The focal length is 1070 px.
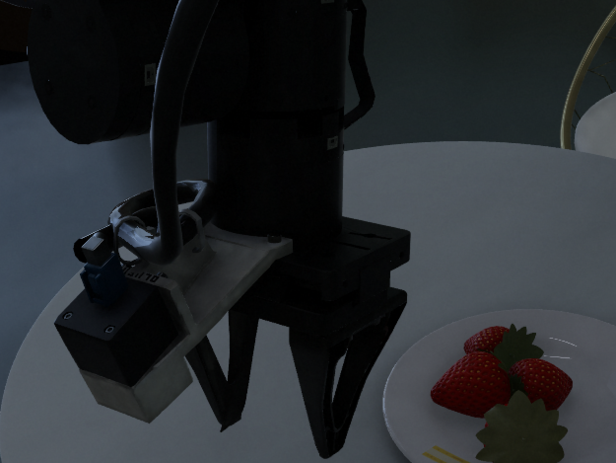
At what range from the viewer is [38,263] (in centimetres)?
213.0

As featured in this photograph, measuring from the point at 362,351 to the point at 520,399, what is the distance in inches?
4.09

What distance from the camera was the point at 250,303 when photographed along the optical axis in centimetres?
43.5

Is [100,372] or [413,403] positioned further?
[413,403]

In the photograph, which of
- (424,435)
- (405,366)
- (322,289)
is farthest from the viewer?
(405,366)

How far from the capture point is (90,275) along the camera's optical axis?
1.227 ft

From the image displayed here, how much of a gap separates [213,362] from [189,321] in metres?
0.095

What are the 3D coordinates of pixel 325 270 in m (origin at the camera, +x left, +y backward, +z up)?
(-0.007, -0.410, -0.015)

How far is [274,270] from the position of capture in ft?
1.390

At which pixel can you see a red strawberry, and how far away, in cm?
(506, 438), 52.5 cm

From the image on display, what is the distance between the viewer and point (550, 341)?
24.32 inches

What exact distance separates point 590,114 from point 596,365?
0.759 meters

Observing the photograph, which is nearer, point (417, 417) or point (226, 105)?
point (226, 105)

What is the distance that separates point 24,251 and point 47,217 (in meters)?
0.134

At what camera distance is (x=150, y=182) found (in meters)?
2.374

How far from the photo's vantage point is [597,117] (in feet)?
4.228

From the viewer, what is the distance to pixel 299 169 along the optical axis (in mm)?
425

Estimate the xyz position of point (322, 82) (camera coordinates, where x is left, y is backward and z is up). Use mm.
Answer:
(-6, -419, 58)
